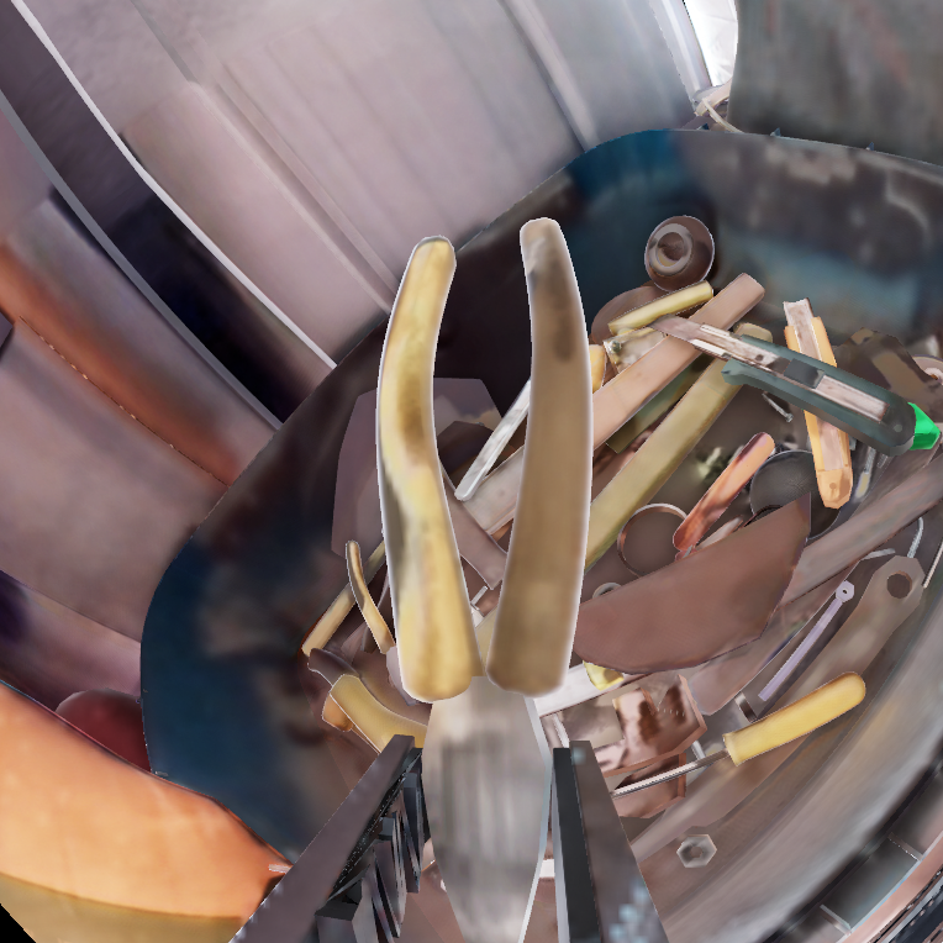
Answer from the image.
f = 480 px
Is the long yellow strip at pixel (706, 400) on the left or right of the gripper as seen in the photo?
Right
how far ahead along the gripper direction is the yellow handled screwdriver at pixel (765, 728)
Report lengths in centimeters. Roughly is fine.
11 centimeters
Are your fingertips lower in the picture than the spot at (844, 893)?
No
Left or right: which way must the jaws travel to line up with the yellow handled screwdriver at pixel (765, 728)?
Right
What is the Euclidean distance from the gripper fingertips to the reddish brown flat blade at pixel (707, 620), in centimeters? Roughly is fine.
17 centimeters
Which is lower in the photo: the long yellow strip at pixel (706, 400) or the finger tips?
The finger tips
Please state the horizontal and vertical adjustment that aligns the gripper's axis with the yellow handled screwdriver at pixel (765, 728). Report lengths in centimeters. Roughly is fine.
Right by 12 centimeters / down by 5 centimeters
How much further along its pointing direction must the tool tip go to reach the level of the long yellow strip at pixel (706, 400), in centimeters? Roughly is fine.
22 centimeters
